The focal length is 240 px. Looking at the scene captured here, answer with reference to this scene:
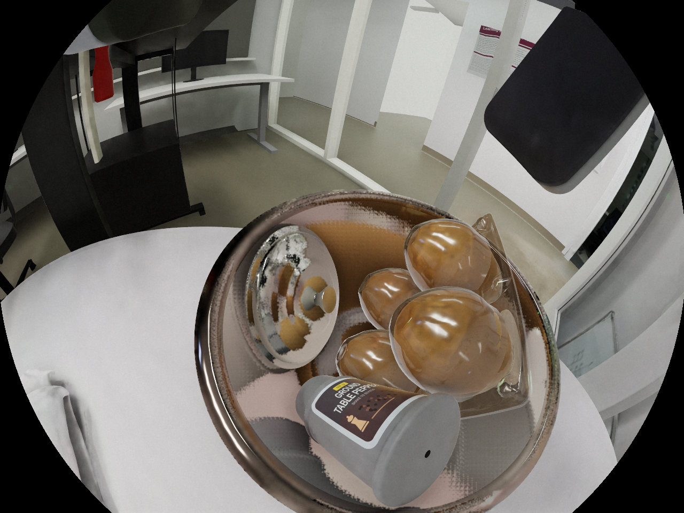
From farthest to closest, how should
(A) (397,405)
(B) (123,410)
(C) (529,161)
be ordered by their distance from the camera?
(B) (123,410), (A) (397,405), (C) (529,161)

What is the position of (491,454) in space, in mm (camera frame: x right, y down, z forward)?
(71, 94, 69)

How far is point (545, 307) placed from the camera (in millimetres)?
974

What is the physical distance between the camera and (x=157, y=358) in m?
0.122

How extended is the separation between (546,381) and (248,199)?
1645mm

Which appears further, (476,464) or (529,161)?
(476,464)

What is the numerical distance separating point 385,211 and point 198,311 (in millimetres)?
141

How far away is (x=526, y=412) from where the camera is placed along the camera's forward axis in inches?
3.12

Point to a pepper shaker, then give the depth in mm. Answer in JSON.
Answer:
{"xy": [414, 436], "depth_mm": 52}

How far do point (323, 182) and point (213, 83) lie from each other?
1.168 metres

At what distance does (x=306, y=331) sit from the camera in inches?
4.92

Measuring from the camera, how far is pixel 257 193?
1540mm

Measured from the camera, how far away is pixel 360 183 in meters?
1.832

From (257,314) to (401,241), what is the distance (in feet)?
0.410

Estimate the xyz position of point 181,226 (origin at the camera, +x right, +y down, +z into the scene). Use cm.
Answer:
(-95.9, -18.1, 119.2)

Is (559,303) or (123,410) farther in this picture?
(559,303)

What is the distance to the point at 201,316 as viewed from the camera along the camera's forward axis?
78 millimetres

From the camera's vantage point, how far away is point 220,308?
0.278ft

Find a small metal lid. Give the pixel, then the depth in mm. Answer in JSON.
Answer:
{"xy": [306, 293], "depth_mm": 126}
